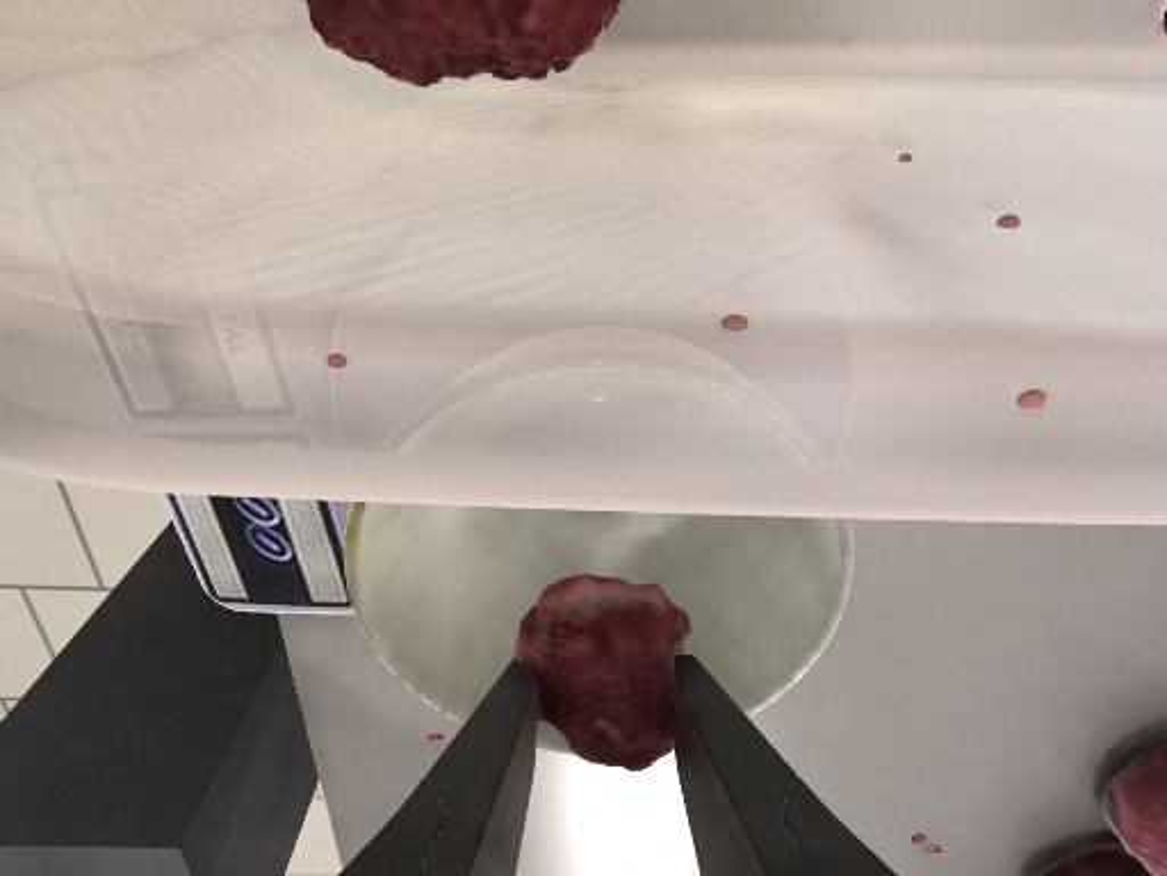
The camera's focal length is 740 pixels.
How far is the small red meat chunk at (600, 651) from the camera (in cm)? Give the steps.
True size ~ 3.3 cm
Edges: (584, 759), (612, 577)
Size in pixels = sqrt((612 - 584)**2 + (759 - 577)**2) = 184 px
Depth = focal length * true size / size in pixels = 740 * 3.3 / 184 = 13.3 cm
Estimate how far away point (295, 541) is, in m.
0.24
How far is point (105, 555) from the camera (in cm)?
139.7
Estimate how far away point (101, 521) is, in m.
1.36
